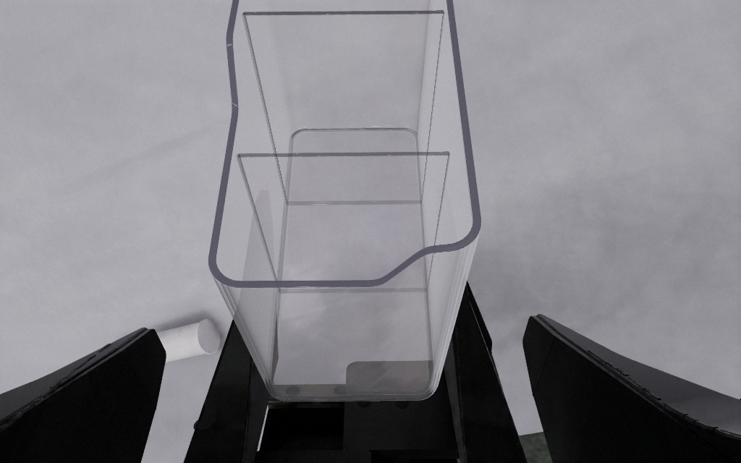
Query: How far does the hand have to reach forward to get level with the white tube bottle located at (207,341)?
Result: 6.9 in
Query: How much more must the gripper move forward for its fingers to be level with the clear plastic divided organizer located at (299,247)?
Result: 2.2 in
Query: lateral offset of the spot at pixel (11,139) from the gripper fingers?
Result: left by 9.4 in
Query: What is the fingertip distance to the spot at pixel (663,275)?
Result: 11.6 in
Query: How far across, left or right, is the white tube bottle located at (207,341) from the jaws?
Result: left by 4.2 in
